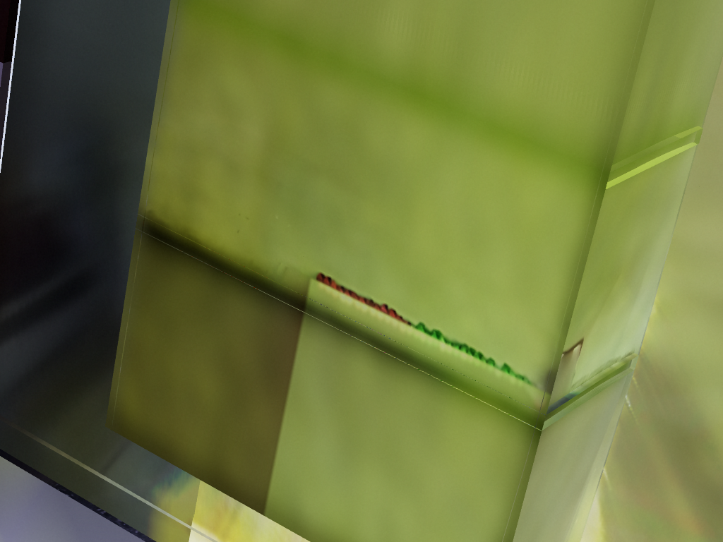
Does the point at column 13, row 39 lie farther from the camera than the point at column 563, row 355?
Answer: yes
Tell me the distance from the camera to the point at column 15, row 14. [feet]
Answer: 14.4 ft
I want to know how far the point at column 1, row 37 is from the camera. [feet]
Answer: 14.4 ft
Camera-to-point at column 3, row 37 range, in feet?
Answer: 14.4 ft
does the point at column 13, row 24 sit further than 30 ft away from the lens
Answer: no
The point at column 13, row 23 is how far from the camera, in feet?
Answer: 14.4 ft
